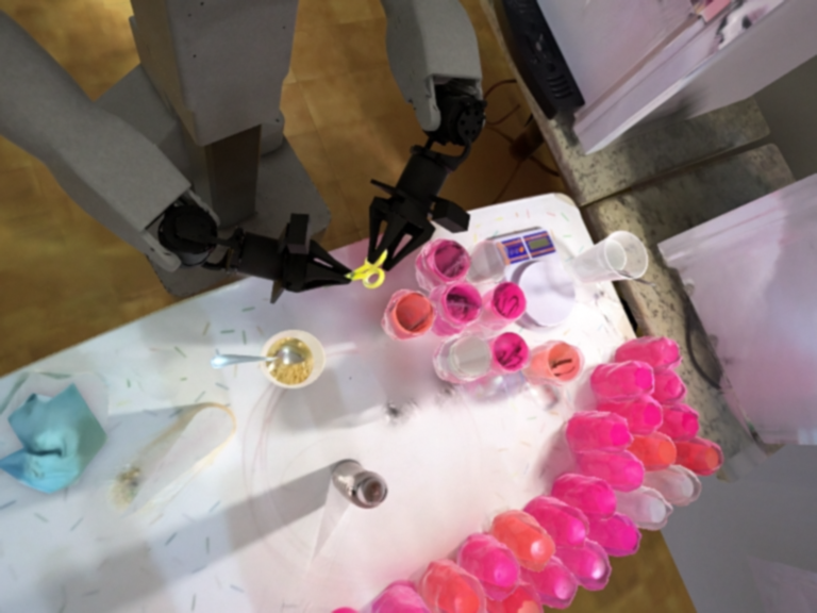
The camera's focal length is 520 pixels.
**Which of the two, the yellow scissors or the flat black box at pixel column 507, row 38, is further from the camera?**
flat black box

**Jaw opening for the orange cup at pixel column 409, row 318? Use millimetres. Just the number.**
88

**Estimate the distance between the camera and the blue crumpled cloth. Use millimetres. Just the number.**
808

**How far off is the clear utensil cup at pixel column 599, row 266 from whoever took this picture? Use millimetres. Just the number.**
1096

